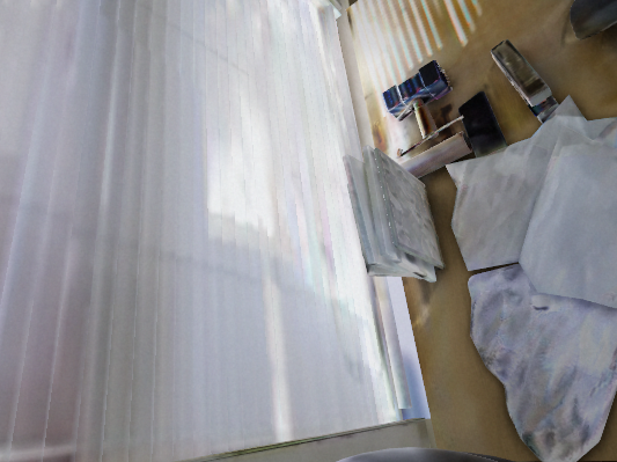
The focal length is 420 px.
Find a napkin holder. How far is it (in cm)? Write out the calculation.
Location: (382, 190)
Edge pixels: (375, 148), (408, 276)
Size in pixels = √((408 − 375)² + (276 − 148)²) = 132 px
True size ≈ 18.9 cm
Distance = focal length × true size ÷ size in pixels = 420 × 18.9 ÷ 132 = 60.1 cm
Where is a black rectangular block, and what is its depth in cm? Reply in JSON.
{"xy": [474, 109], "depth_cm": 67.4}
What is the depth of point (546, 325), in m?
0.515
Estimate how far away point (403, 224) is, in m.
0.579
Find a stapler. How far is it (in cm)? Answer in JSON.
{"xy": [516, 70], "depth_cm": 60.5}
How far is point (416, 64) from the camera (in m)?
0.783
